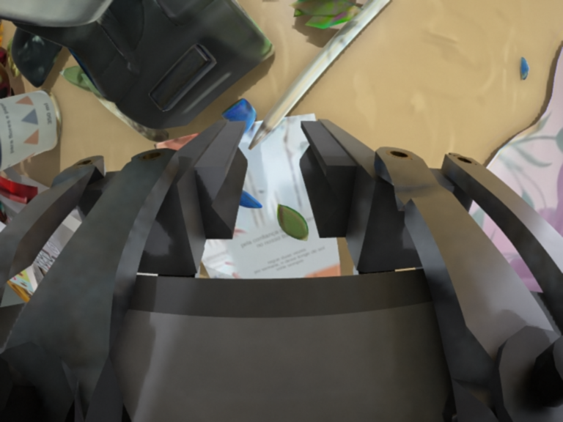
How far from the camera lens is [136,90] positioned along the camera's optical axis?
9.6cm

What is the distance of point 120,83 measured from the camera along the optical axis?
0.092 metres

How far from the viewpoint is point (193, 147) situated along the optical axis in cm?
6.8

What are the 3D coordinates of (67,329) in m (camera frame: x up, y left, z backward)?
(-0.009, 0.017, -0.014)

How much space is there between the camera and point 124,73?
0.090m

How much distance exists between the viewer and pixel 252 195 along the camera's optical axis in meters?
0.166

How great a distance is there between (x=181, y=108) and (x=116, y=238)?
0.110 metres

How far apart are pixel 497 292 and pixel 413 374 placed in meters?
0.011

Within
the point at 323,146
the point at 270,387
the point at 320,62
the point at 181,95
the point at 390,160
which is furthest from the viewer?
the point at 320,62

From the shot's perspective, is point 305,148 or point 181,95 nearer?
point 181,95

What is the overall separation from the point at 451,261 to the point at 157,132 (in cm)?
17.4

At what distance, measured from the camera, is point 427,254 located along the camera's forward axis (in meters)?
0.025

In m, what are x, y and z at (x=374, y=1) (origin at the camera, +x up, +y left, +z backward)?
(0.111, -0.050, -0.098)

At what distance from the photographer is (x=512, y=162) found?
0.123 m

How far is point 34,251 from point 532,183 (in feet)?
0.807

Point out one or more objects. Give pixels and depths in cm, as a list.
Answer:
- green leaf cuttings (330, 15): 9.8 cm
- single green leaf (286, 223): 16.7 cm
- white writing utensil (374, 5): 9.9 cm

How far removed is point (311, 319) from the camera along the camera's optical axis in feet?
0.071

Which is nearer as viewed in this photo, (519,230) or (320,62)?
(519,230)
